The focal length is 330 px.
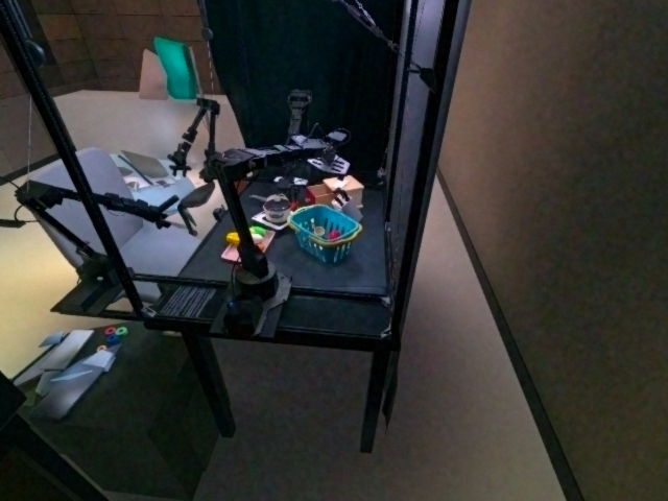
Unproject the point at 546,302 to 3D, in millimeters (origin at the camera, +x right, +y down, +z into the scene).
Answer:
(981, 239, 1502)

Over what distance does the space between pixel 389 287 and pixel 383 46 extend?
1176 millimetres

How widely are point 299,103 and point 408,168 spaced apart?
760 mm

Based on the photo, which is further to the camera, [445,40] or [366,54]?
[366,54]

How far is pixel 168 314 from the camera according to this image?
1.01 m

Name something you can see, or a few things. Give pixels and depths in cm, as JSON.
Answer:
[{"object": "teal basket", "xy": [308, 213], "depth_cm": 129.9}, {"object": "white toy stove", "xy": [273, 227], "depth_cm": 136.2}]

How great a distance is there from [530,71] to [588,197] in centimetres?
94.2

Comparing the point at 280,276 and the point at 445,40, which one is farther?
the point at 280,276

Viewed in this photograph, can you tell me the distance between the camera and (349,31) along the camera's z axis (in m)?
1.51

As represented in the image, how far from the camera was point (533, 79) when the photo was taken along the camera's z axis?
1753 millimetres

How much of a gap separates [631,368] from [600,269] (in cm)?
34.3

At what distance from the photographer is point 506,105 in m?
2.07

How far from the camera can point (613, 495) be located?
106.2cm

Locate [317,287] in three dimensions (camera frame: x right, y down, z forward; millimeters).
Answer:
(-56, 127, 1116)

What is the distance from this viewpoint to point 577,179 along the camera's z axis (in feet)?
4.40

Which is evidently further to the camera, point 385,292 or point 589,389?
point 589,389

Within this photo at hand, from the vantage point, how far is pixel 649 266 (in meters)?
0.99

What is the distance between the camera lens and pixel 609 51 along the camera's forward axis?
1.22 metres
